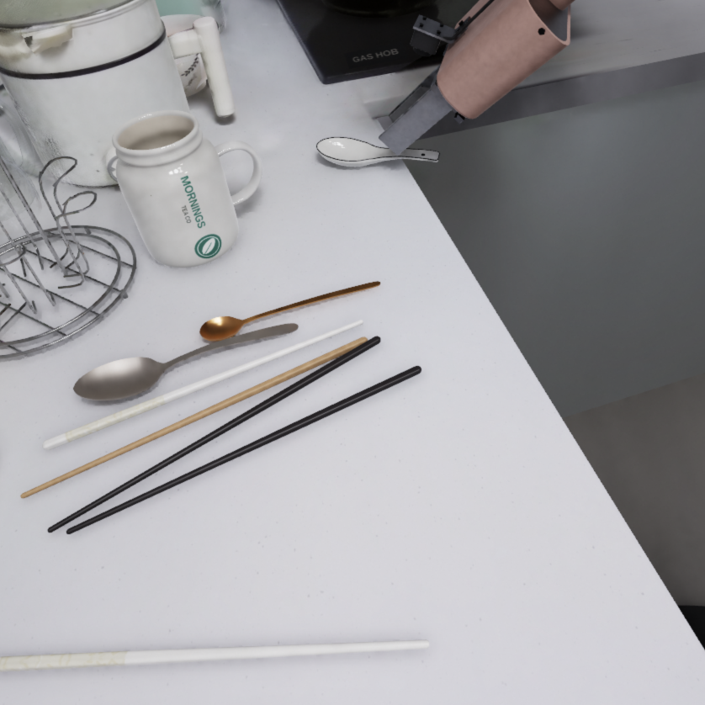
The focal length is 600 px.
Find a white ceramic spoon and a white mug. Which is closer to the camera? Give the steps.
White ceramic spoon: at (342, 151), depth ≈ 64.0 cm
White mug: at (191, 192), depth ≈ 47.4 cm
Compare the depths: 47.4 < 64.0
Closer: white mug
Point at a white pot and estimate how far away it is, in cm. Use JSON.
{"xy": [139, 23], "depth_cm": 55.6}
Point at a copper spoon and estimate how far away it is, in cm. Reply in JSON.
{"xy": [214, 331], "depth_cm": 45.9}
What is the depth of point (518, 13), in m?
0.431
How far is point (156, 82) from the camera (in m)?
0.592
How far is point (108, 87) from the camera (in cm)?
55.6
